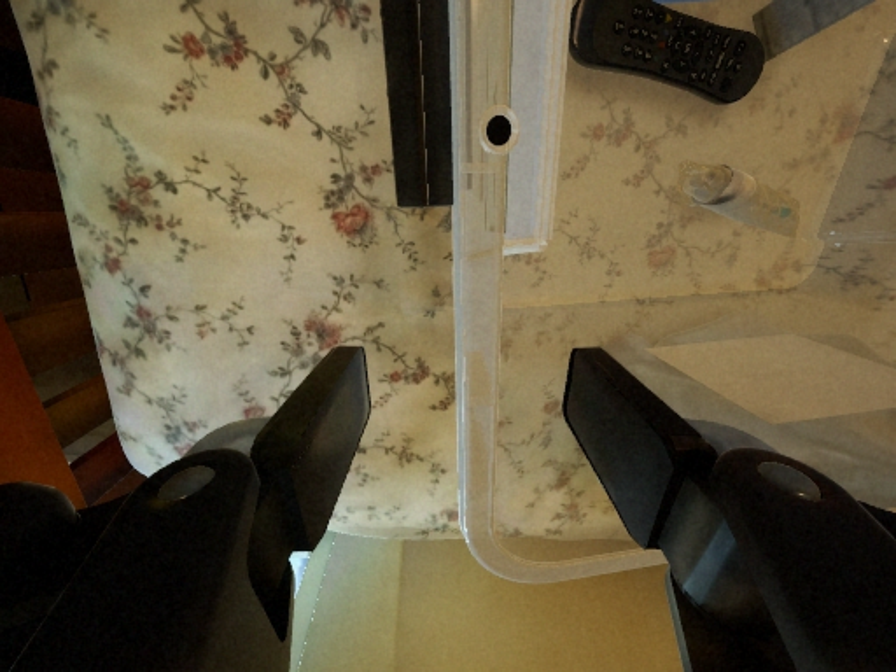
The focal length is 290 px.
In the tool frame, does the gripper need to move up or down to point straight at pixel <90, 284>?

down

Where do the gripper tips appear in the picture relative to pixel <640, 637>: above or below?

above

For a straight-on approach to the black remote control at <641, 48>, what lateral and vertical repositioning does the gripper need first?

164 mm to the right / 175 mm up

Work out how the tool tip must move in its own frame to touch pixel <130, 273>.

312 mm to the left / 12 mm down / 212 mm forward

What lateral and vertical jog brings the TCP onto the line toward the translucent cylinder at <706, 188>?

255 mm to the right / 66 mm up

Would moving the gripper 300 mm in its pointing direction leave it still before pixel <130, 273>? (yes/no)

no

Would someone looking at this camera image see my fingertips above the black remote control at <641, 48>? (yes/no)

no

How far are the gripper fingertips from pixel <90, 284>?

about 432 mm

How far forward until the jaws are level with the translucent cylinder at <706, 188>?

about 257 mm

